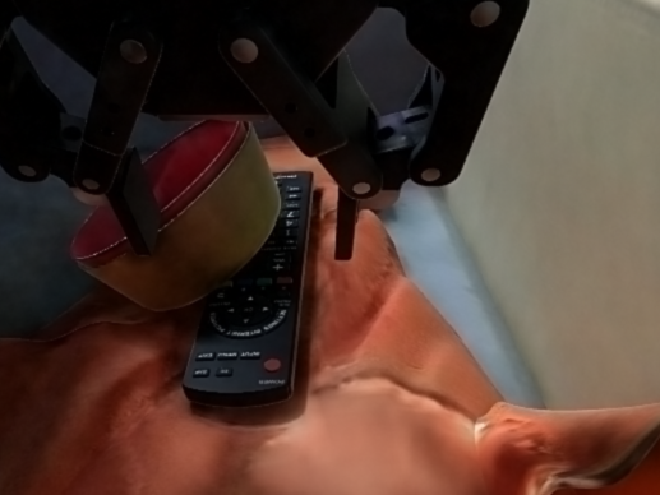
Say the depth of the bowl at pixel (247, 225). In mm, please.
Answer:
282
How far from the bowl at pixel (247, 225) is the spot at (354, 393)? In mm, please.
Answer:
100
How far does the camera sit from the spot at (435, 237)? In mm, please.
Answer:
413
What distance separates the spot at (441, 128) from the camera? In mm, please.
Answer:
153
How much distance separates the camera from the spot at (381, 52)? In mm, please.
Answer:
491
Which is farther out, the spot at (181, 47) or the spot at (354, 393)?
Answer:
spot at (354, 393)
Need to know the nearer one: the spot at (301, 412) or the spot at (384, 140).
Answer:
spot at (384, 140)
